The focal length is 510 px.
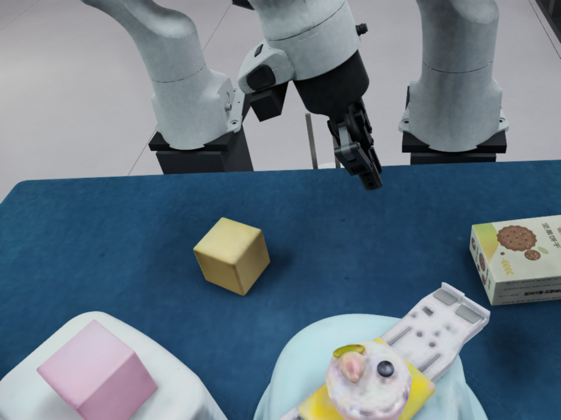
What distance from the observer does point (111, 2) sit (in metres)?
0.816

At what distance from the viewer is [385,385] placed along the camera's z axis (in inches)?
16.32

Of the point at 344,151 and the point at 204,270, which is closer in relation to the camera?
the point at 344,151

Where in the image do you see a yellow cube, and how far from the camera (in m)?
[227, 261], 0.677 m

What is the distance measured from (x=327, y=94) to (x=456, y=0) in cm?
32.9

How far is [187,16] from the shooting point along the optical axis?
2.962 ft

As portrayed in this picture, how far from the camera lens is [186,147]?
998mm

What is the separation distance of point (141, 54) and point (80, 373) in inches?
24.20

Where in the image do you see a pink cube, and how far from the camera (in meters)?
[98, 358], 0.478 meters

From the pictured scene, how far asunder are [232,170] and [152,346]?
54.9 centimetres

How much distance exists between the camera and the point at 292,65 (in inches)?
19.67

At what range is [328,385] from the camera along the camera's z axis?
16.72 inches

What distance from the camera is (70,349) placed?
49.2 cm

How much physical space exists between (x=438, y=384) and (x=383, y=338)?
64 mm

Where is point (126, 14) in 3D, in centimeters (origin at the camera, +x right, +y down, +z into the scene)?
(-25.1, -32.0, 83.1)

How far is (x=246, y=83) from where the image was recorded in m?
0.528

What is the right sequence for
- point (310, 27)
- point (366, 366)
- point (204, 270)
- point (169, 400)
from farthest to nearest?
point (204, 270), point (169, 400), point (310, 27), point (366, 366)

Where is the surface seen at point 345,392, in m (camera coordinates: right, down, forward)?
(0.053, 0.150, 0.415)

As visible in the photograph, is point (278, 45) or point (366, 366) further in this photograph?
point (278, 45)
